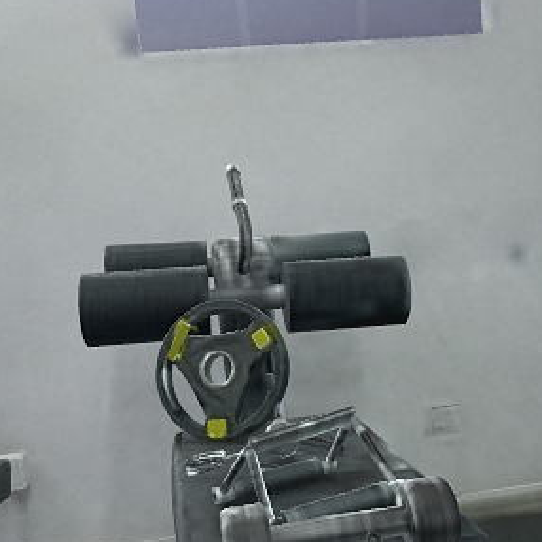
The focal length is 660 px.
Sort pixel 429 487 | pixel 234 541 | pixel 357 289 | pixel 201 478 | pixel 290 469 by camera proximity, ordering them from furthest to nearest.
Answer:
pixel 357 289
pixel 201 478
pixel 290 469
pixel 429 487
pixel 234 541

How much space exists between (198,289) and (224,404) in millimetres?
235

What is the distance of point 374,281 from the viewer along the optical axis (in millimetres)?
1288

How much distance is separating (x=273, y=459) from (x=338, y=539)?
1.332 feet

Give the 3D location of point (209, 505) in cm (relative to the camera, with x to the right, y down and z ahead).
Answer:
(-8.1, 30.8, 84.4)

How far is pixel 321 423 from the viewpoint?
80.8cm

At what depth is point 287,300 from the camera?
130.0cm

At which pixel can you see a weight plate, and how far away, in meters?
[213,404], 1.169 meters

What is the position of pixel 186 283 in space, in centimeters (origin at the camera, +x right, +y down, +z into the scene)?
(-16.1, 2.6, 126.9)

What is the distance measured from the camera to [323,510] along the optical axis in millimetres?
722

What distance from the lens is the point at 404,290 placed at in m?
1.289

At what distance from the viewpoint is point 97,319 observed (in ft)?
4.078

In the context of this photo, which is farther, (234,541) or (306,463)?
(306,463)

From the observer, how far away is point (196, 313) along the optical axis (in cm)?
122.2

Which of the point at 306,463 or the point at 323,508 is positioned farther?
the point at 306,463

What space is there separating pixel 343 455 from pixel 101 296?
0.549 metres

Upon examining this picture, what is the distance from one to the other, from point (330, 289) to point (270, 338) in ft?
0.621

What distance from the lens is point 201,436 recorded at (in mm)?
1160

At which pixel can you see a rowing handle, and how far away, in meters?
(247, 482), 0.845 meters
